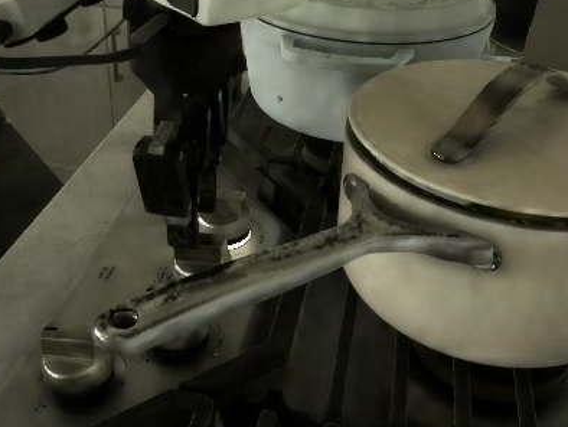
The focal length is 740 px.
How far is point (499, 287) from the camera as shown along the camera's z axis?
0.393 m

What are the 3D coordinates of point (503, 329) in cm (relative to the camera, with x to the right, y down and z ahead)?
(11.8, 6.2, 40.7)

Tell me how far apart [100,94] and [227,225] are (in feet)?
5.147

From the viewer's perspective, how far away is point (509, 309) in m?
0.399

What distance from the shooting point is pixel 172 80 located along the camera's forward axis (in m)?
0.432

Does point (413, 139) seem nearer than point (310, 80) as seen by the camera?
Yes

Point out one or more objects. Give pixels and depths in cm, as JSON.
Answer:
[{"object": "white saucepan", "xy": [391, 260], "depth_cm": 42.3}, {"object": "cream lid", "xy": [467, 155], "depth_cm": 40.1}, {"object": "hob grate", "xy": [199, 423], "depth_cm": 40.4}]

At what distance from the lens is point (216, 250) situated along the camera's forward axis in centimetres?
52.7

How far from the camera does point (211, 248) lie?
0.527 meters

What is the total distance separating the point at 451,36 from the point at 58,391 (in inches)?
16.11

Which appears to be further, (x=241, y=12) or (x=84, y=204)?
(x=84, y=204)

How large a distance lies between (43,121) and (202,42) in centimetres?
183.3

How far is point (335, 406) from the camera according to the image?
0.419 meters

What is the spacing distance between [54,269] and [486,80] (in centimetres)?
35.4

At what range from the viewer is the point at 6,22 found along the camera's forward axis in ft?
1.264

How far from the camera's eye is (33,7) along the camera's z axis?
389 mm

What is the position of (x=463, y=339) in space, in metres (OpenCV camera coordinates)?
(0.099, 0.069, 0.418)

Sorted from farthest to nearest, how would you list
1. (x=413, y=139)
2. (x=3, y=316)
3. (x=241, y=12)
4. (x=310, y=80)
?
1. (x=310, y=80)
2. (x=3, y=316)
3. (x=413, y=139)
4. (x=241, y=12)
